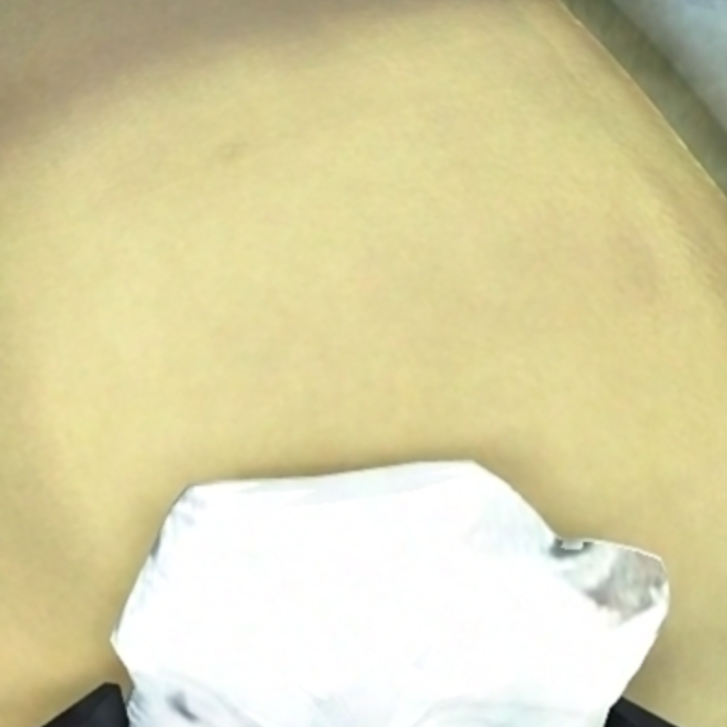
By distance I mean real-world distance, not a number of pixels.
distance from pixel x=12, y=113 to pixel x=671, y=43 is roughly 7.5 inches
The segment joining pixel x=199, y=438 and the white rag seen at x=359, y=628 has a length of 2.1 inches.
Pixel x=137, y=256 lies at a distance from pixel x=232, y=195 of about 1.1 inches.
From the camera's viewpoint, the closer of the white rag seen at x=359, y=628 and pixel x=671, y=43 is the white rag seen at x=359, y=628.
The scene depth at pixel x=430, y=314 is 5.1 inches.
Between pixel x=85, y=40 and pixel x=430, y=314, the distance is 5.5 inches.
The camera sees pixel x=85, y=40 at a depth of 5.8 inches.
